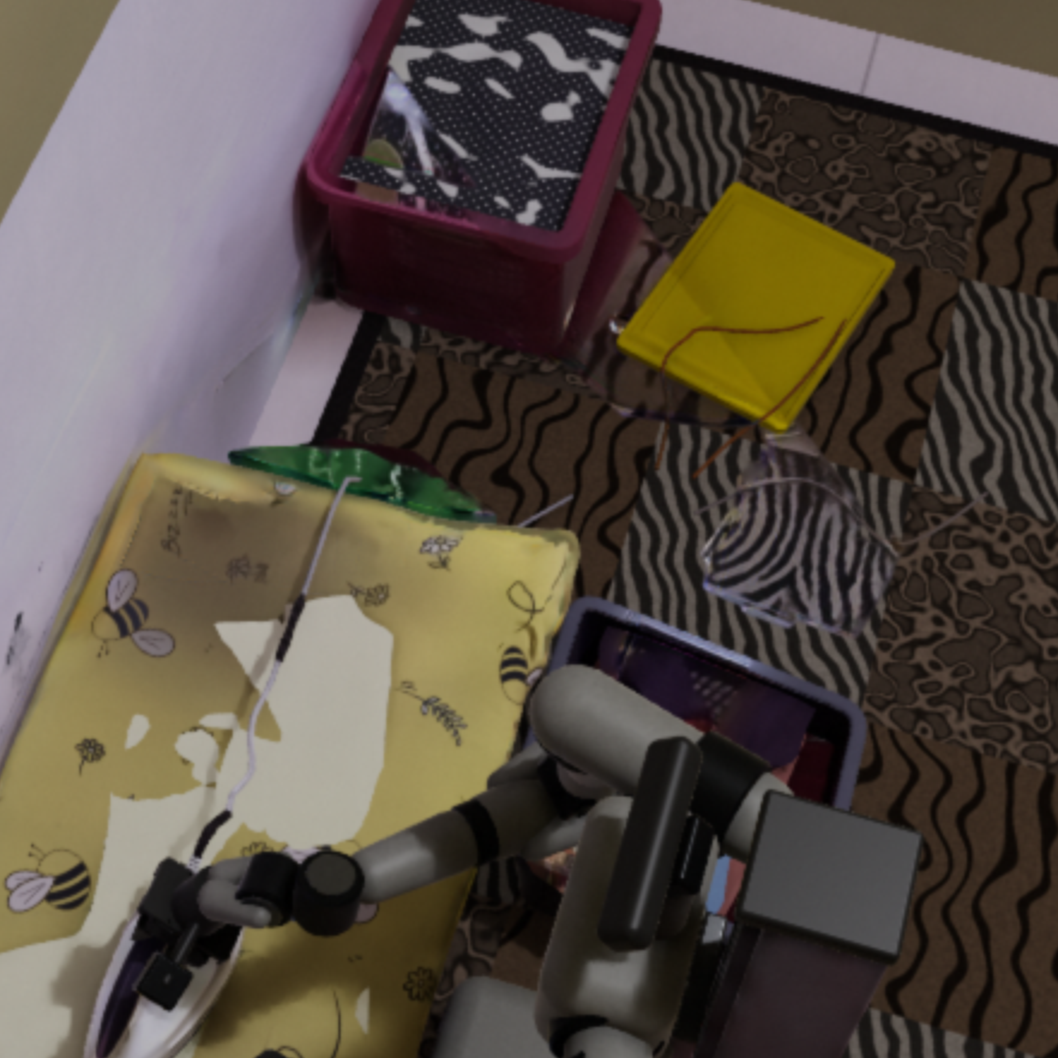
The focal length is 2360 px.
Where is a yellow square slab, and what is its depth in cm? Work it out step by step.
Position in the image: (804, 262)
Edge pixels: (679, 253), (834, 357)
Apparent span = √((834 − 679)² + (357 − 253)²) = 187 px
Real span ≈ 29.4 cm
Depth = focal length × real span ÷ apparent span = 2360 × 29.4 ÷ 187 = 371.0 cm
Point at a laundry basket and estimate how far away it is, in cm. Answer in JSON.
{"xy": [584, 622], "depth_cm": 306.7}
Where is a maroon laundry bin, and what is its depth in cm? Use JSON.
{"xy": [413, 243], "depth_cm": 336.6}
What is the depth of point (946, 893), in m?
3.107
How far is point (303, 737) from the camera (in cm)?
263.2
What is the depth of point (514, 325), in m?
3.473
